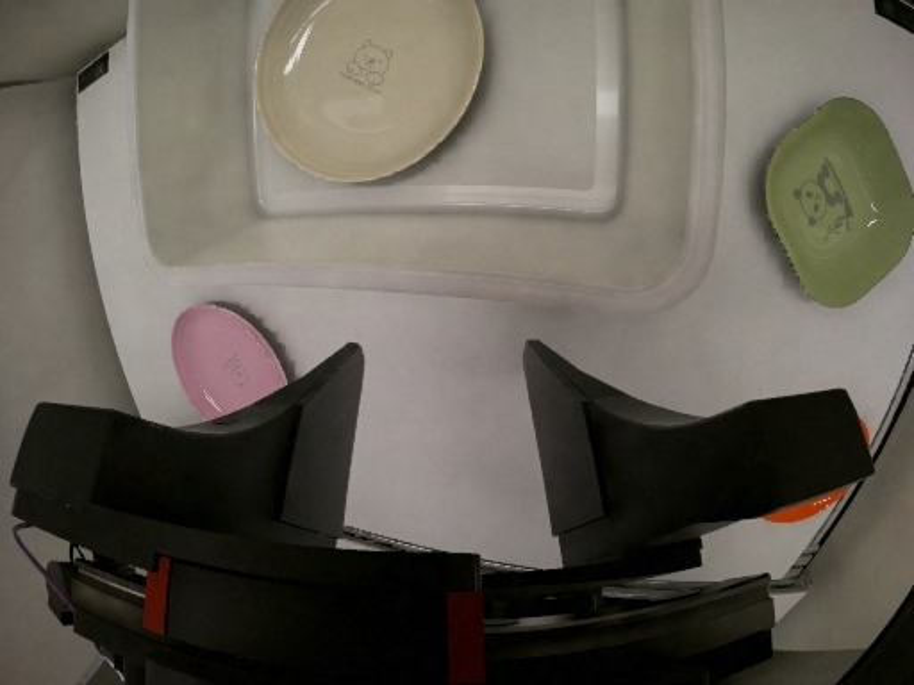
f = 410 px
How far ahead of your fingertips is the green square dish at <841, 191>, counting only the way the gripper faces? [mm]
Roughly 132 millimeters

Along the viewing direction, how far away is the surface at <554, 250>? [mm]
Roughly 228 millimeters

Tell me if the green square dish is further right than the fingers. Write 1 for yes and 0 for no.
1

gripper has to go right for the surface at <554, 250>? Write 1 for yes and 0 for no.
1

